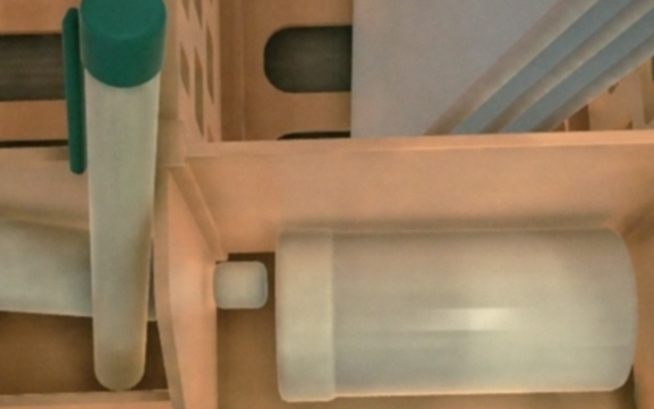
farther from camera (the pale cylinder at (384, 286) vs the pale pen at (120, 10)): pale cylinder
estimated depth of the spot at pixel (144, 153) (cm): 13
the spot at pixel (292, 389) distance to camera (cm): 18
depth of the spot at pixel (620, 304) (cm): 18
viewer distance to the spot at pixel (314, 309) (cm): 18
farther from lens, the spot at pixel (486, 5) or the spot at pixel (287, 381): spot at pixel (287, 381)
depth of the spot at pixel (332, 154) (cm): 15
